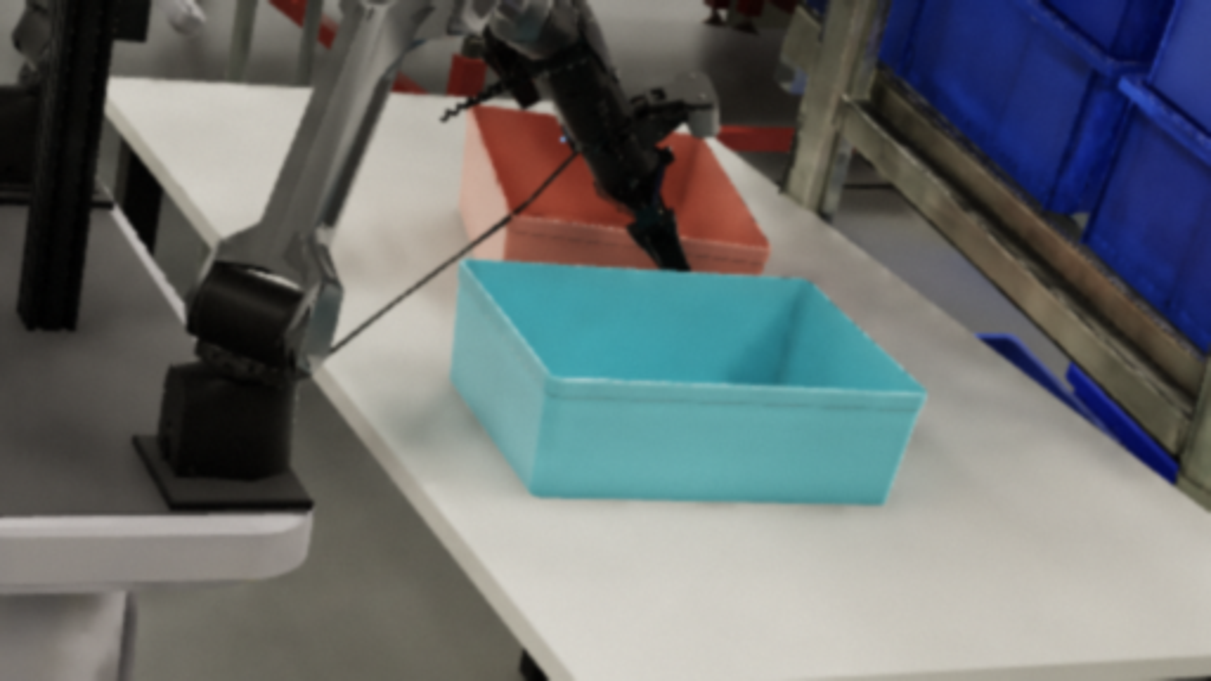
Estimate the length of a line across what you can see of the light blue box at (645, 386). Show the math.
Actual span ≈ 37.8 cm
Edge pixels: (449, 375), (924, 403)
Span in pixels = √((924 − 449)² + (403 − 375)²) = 476 px
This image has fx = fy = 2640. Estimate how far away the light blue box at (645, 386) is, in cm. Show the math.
Depth = focal length × actual span ÷ span in pixels = 2640 × 37.8 ÷ 476 = 209.6 cm
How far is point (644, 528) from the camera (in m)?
1.953
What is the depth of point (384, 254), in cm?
239.2
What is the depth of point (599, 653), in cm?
175.6
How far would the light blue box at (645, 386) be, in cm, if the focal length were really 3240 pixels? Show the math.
Depth = focal length × actual span ÷ span in pixels = 3240 × 37.8 ÷ 476 = 257.3 cm
